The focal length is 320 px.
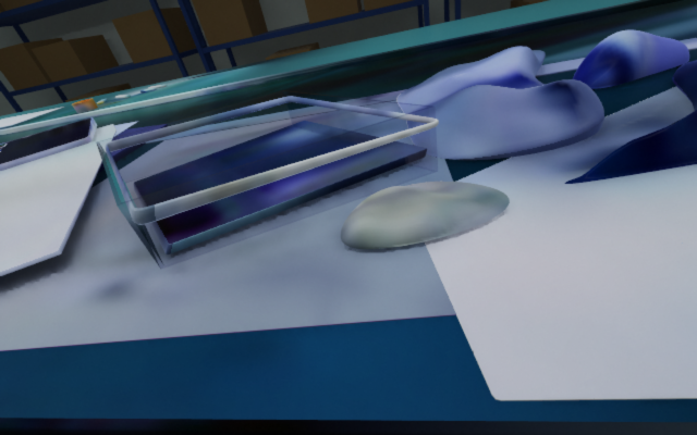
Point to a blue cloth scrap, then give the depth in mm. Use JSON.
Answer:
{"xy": [645, 50], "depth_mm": 308}

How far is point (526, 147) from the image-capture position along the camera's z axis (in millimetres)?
232

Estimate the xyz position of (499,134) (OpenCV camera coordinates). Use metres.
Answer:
(0.112, -0.062, 0.242)

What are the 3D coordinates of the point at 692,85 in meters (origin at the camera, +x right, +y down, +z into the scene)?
(0.277, -0.107, 0.262)

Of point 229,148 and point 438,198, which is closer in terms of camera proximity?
point 438,198

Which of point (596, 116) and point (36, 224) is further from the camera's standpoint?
point (36, 224)

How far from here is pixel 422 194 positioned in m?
0.205

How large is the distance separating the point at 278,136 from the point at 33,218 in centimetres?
23.1

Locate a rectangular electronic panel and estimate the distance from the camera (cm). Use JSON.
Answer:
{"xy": [83, 131], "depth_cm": 54.2}

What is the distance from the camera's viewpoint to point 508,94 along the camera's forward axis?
0.266 metres

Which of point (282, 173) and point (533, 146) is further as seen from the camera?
point (533, 146)

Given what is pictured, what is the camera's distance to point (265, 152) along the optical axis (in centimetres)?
32.4

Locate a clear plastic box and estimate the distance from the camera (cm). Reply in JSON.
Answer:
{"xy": [388, 134], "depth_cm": 20.8}

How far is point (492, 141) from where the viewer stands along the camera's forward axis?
0.241m

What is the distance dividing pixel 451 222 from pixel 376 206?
44 mm

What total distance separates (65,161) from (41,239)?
25.8 cm

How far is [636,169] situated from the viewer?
0.192 metres

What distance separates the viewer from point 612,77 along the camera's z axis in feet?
1.012

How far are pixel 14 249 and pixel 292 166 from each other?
0.224 meters

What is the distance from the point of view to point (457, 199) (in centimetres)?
19.7
